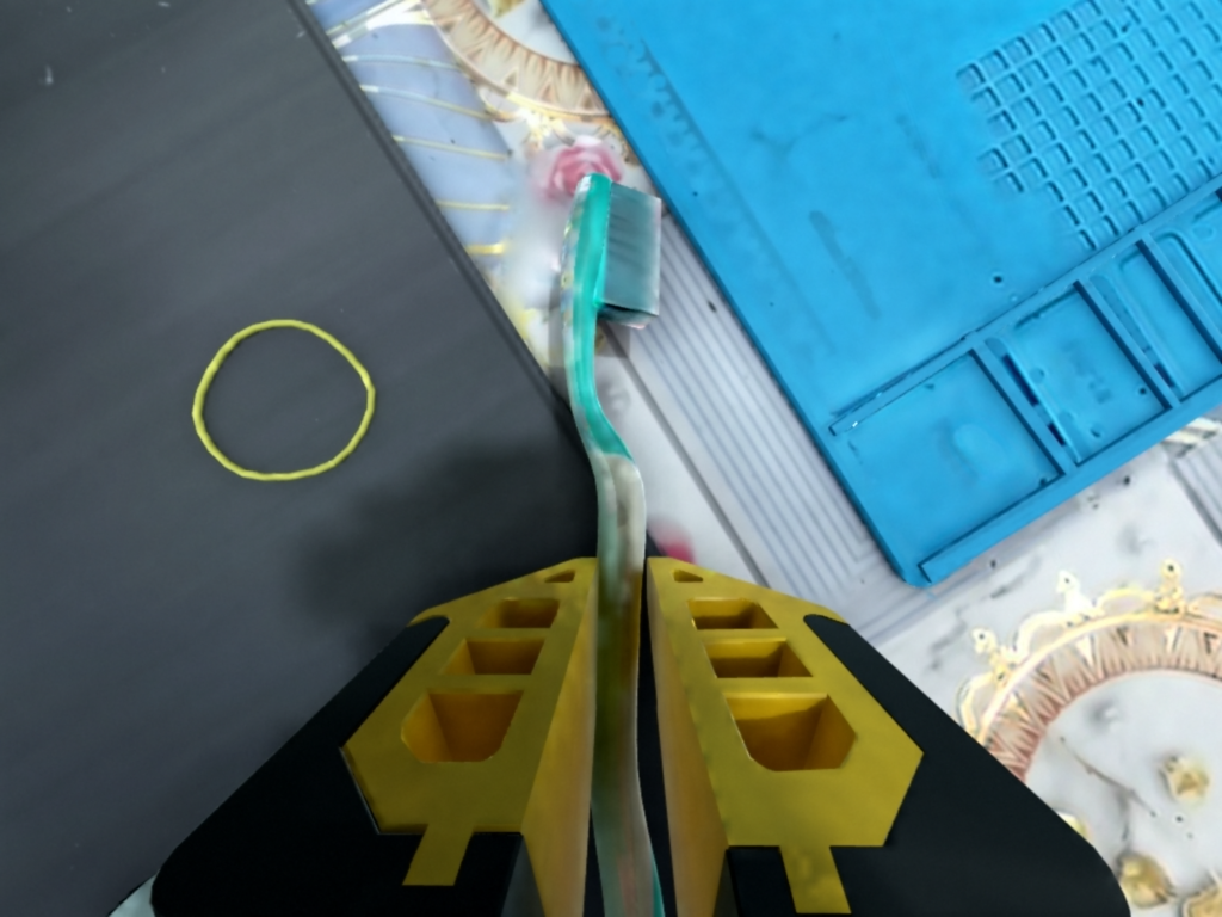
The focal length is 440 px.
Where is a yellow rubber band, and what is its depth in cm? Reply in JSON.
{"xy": [241, 336], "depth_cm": 11.9}
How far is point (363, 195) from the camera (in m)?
0.123
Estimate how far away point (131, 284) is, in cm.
12.1
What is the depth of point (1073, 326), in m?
0.122
